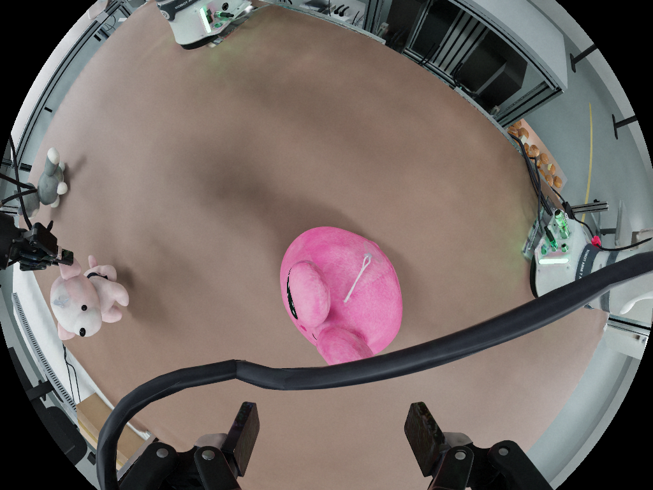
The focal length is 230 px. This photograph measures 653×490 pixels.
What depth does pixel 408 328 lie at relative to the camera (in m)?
0.37

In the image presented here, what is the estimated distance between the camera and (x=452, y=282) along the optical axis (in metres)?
0.37

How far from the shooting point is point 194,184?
1.208 feet

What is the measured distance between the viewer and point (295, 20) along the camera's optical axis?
36.7cm

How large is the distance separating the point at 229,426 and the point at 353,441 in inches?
10.84

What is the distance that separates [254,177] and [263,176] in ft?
0.05

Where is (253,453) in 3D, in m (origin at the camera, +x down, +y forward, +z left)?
(0.496, 0.372, 0.174)

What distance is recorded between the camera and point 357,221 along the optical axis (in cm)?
37.1

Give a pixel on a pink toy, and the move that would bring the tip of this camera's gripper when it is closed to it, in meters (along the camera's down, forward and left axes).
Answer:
(354,299), offset (-0.036, 0.116, -0.025)

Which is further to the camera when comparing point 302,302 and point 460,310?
point 460,310

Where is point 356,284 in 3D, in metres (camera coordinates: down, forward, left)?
(0.039, 0.229, -0.030)

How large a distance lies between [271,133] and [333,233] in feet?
0.75

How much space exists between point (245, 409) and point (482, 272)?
17.55 inches

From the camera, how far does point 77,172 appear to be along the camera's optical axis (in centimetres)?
36.3

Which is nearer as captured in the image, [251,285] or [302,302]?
[302,302]

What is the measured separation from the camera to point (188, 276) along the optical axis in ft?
1.21

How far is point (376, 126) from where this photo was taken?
37.1cm
